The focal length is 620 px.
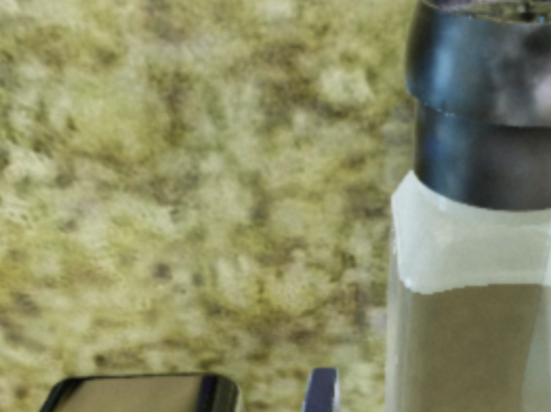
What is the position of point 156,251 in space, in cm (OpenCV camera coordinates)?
(-3.8, 1.6, 21.8)

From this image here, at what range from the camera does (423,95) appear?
140mm

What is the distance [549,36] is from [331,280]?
0.390ft

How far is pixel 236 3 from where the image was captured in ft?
0.577

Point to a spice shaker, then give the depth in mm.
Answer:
(482, 280), 145 mm

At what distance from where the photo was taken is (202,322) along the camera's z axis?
0.232 meters

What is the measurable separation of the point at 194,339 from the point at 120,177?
68mm

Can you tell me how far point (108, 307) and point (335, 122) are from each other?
0.107 m

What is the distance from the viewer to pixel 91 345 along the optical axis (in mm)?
242

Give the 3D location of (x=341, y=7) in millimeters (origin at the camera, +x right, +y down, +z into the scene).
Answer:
(19, -52, 173)

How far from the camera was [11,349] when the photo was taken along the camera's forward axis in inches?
9.72

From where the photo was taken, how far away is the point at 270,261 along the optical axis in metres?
0.215

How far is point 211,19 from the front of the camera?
7.04 inches

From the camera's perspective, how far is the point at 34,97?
0.196 m

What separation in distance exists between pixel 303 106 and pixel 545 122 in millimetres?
78
